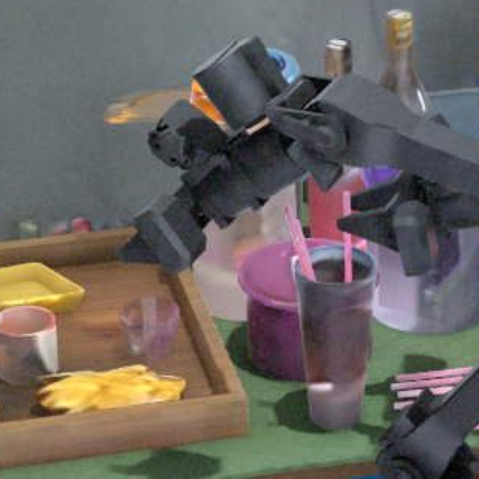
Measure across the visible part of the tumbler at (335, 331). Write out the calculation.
True size ≈ 18.4 cm
Endpoints: (335, 246), (335, 429)
Size in the image = 429 - 246 = 183 px
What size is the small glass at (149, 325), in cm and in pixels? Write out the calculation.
True size ≈ 7.3 cm
Endpoints: (149, 296), (149, 363)
Size in the image = 363 - 296 = 67 px
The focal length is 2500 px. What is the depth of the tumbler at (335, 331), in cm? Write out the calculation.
Depth = focal length * true size / size in the image = 2500 * 18.4 / 183 = 251.4 cm
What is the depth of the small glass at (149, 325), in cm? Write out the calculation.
Depth = focal length * true size / size in the image = 2500 * 7.3 / 67 = 272.4 cm
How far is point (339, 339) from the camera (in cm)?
244.1
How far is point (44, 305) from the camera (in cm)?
270.4
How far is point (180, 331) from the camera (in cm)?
266.9
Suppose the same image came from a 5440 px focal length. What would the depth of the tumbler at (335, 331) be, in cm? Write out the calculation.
Depth = focal length * true size / size in the image = 5440 * 18.4 / 183 = 547.0 cm
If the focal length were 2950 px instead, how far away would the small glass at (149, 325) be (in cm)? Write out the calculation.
Depth = focal length * true size / size in the image = 2950 * 7.3 / 67 = 321.4 cm
